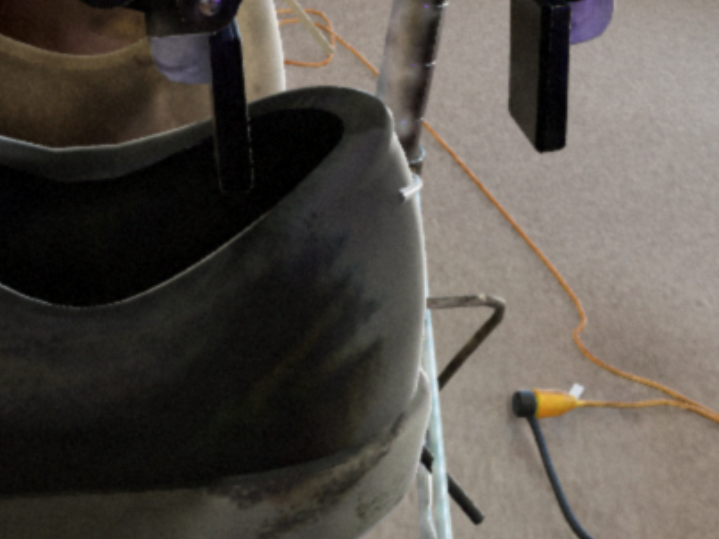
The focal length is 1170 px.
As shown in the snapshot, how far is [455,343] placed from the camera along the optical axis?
1.420 meters

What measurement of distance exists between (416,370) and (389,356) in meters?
0.017

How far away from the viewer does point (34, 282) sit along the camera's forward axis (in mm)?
305

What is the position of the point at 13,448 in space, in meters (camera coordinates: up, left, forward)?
(-0.038, 0.073, 0.256)

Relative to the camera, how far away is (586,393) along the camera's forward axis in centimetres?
137.2

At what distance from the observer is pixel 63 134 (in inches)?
13.44

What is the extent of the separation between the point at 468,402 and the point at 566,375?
5.75 inches

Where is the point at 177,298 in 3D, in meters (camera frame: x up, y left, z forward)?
(-0.006, 0.039, 0.260)

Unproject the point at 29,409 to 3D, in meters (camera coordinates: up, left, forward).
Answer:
(-0.029, 0.069, 0.254)

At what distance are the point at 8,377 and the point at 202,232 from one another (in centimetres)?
7.2

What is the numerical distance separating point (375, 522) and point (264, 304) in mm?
73

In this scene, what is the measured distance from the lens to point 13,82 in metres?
0.338

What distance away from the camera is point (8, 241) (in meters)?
0.302

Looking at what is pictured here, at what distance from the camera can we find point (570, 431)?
1.308m

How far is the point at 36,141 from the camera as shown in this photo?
13.39 inches

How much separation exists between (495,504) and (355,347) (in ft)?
3.109

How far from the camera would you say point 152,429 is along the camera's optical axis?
0.858ft
